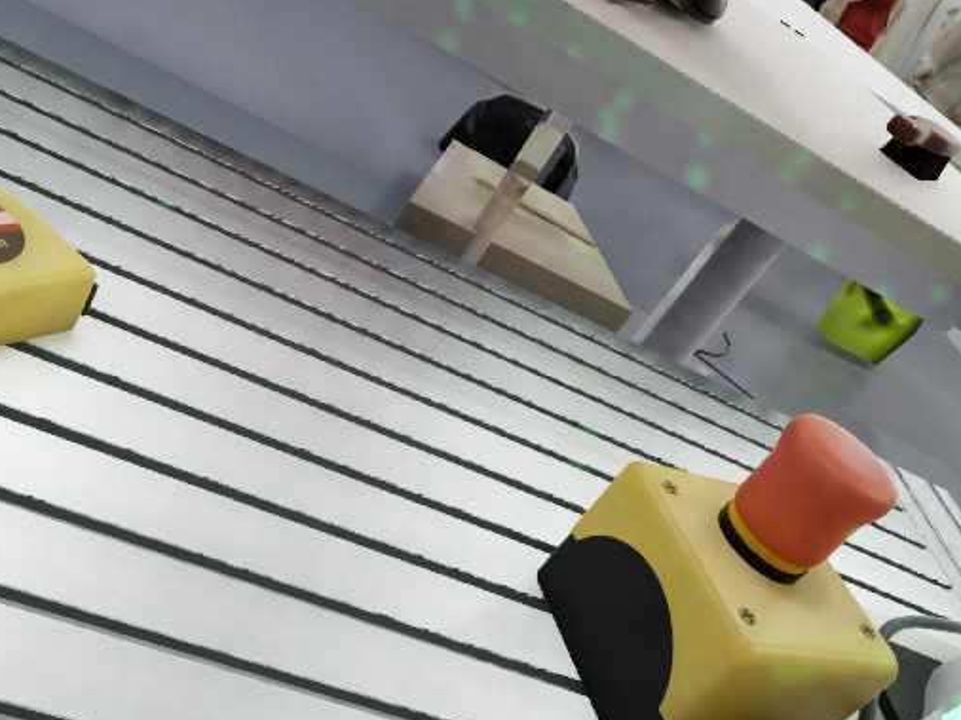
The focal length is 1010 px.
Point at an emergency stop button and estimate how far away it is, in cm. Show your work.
Pixel: (703, 624)
Endpoints: (599, 496), (866, 702)
Size in pixels = sqrt((866 - 599)^2 + (702 - 496)^2) = 337 px
Actual size ≈ 10.1 cm
Distance from the camera = focal length * actual size / size in pixels = 1010 * 10.1 / 337 = 30.3 cm
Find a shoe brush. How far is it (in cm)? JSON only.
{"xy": [916, 133], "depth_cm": 56.1}
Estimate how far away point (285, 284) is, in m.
0.411
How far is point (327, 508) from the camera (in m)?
0.321
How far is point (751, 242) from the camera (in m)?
0.846
